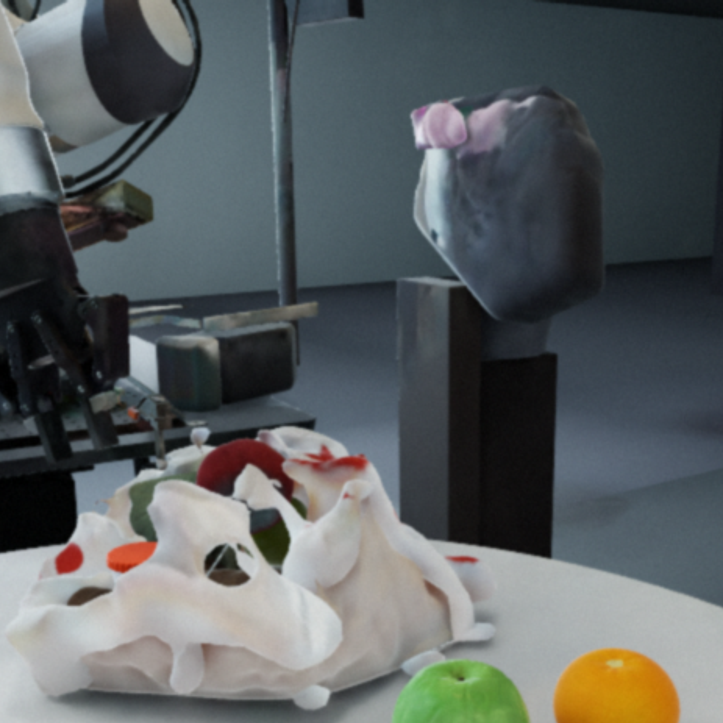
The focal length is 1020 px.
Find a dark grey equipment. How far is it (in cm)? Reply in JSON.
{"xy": [256, 349], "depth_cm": 128.2}
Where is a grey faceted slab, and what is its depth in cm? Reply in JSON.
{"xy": [483, 155], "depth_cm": 176.6}
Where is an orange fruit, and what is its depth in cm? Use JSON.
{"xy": [639, 695], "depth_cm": 57.5}
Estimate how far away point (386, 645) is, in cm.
69.9
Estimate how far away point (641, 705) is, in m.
0.573
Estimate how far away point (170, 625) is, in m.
0.620
